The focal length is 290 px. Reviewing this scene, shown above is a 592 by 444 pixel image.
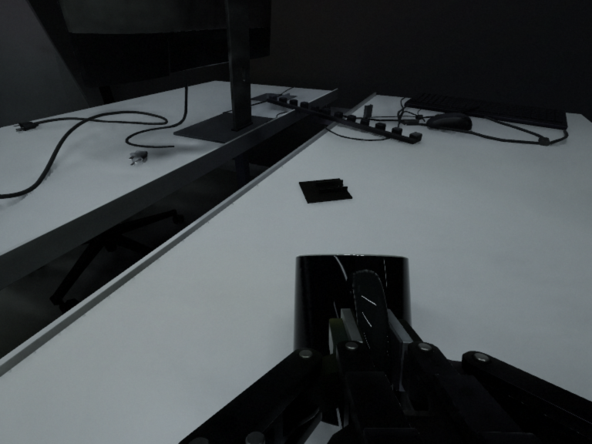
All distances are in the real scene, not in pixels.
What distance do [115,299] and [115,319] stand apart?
2.8cm

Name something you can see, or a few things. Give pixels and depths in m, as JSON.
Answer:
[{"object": "mouse", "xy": [459, 122], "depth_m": 0.775}, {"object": "small flat black rectangle", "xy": [321, 191], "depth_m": 0.489}, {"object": "keyboard", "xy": [449, 105], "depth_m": 0.965}, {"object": "long black bar", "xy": [395, 135], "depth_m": 0.721}]

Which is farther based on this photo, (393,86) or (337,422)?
(393,86)

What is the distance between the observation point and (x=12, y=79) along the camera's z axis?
109.1cm

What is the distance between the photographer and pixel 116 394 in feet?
0.745

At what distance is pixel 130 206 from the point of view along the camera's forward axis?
47.8 centimetres

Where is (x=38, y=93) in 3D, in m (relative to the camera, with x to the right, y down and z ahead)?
(-1.028, -0.513, 1.157)

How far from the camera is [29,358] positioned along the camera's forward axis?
25.1 centimetres

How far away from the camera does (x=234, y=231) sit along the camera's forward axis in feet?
1.331

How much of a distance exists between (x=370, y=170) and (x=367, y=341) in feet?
1.601

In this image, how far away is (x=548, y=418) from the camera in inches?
3.39

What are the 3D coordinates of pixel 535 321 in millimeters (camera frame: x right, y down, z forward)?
(236, 98, 285)

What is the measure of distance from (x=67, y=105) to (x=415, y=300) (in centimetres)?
154.8

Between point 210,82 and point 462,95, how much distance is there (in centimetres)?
122.9

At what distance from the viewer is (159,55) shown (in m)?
0.558

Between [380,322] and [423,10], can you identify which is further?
[423,10]

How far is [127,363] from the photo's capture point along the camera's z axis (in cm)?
24.8

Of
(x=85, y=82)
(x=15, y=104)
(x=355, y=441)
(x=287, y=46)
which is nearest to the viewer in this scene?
(x=355, y=441)
